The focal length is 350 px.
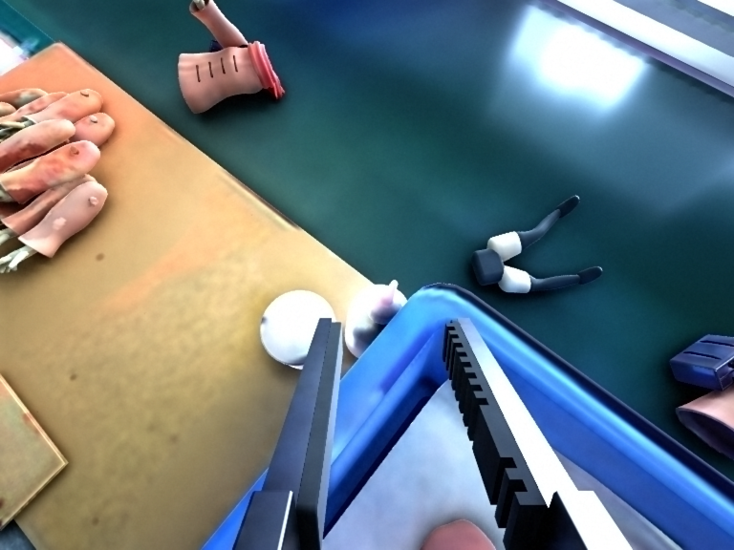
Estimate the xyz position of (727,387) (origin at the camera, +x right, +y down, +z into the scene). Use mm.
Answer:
(225, 70, 215)

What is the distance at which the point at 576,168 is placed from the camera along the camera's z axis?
306mm

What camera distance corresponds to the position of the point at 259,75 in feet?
0.96

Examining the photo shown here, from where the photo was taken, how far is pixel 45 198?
23.9 centimetres

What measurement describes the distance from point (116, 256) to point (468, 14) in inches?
16.34

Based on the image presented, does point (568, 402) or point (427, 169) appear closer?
point (568, 402)

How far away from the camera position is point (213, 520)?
19.4cm

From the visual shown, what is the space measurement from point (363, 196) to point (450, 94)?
5.63 inches

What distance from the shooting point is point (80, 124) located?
0.886 ft

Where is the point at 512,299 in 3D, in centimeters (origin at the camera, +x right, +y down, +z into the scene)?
(11.1, 1.9, 26.3)

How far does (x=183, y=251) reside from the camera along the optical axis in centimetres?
25.1

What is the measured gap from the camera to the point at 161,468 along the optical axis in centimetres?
20.3

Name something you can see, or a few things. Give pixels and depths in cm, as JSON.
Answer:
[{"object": "pink waisted cylinder", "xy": [248, 72], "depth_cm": 29.2}]

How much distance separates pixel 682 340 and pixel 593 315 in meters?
0.07

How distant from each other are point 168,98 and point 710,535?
464 millimetres

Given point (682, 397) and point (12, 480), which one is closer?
point (12, 480)

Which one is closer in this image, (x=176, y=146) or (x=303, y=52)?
(x=176, y=146)

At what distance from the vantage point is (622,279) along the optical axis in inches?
10.63
